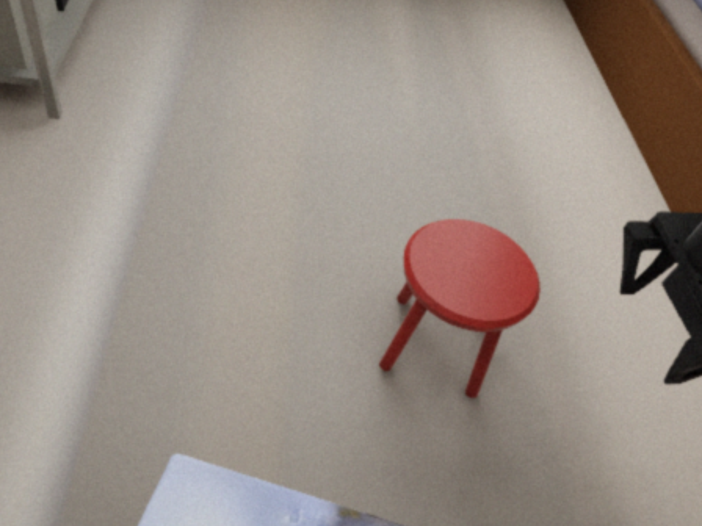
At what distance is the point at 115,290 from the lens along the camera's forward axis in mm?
1371

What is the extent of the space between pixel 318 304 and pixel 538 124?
3.673 feet

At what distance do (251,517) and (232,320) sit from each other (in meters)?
0.77

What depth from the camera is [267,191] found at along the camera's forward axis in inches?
65.26

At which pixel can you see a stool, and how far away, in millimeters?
(477, 274), 1202 millimeters

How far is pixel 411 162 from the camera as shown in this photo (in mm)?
1846

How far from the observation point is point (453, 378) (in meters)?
1.37

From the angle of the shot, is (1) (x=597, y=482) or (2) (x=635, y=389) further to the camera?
(2) (x=635, y=389)

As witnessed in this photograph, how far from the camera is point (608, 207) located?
186.8cm

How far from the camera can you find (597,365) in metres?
1.46

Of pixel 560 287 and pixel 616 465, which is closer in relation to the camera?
pixel 616 465

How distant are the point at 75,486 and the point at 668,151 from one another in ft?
6.14

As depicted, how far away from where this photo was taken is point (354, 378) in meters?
1.33

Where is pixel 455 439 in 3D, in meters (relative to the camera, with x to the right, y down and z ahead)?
(0.217, 0.366, 1.273)

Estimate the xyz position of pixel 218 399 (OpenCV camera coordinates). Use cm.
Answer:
(-26.6, 27.6, 124.2)

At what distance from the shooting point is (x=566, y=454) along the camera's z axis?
4.242ft

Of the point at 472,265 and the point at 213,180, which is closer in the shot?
the point at 472,265

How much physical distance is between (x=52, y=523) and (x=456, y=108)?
164.7 cm
